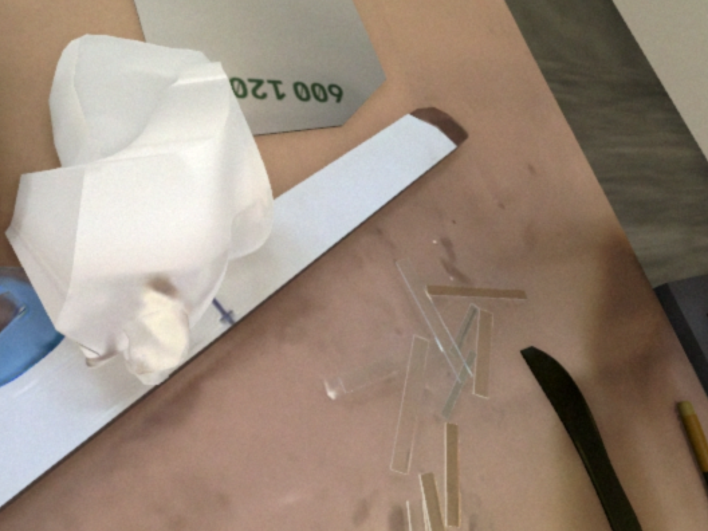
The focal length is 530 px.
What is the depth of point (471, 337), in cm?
40.6
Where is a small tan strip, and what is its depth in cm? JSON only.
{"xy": [431, 504], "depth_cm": 33.3}
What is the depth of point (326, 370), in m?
0.345
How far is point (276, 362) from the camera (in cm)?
33.4
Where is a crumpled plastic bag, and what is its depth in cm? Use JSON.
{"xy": [146, 114], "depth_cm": 30.4}
